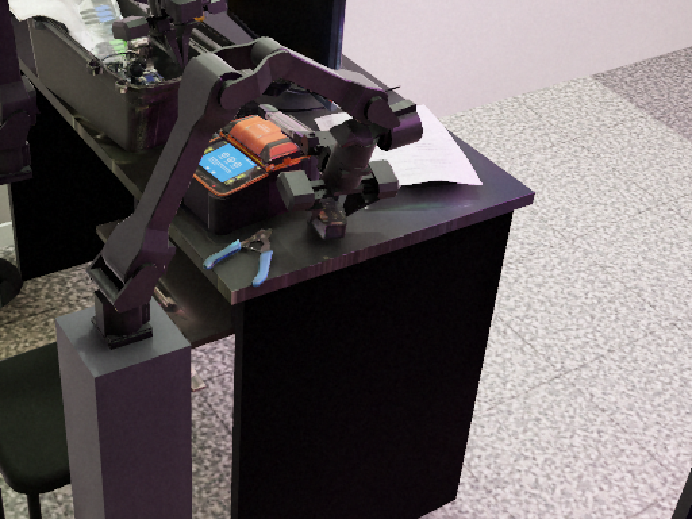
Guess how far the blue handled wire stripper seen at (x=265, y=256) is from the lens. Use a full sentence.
Measured from the camera, the blue handled wire stripper seen at (x=265, y=256) is 1.66 m away.

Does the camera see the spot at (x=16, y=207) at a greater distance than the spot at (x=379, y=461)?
Yes.

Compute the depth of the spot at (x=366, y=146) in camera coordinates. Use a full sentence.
The spot at (x=366, y=146) appears at a camera distance of 1.57 m.

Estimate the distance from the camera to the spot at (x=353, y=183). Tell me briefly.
The spot at (x=353, y=183) sits 1.63 m from the camera.

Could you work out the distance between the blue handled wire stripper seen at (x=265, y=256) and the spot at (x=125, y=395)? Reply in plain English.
Straight-line distance, the blue handled wire stripper seen at (x=265, y=256) to the spot at (x=125, y=395): 0.32 m.

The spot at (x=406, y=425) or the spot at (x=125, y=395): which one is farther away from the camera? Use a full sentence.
Comparing the spot at (x=125, y=395) and the spot at (x=406, y=425), the more distant object is the spot at (x=406, y=425).

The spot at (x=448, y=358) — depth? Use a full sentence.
Seen from the camera, the spot at (x=448, y=358) lies at a depth of 2.04 m.

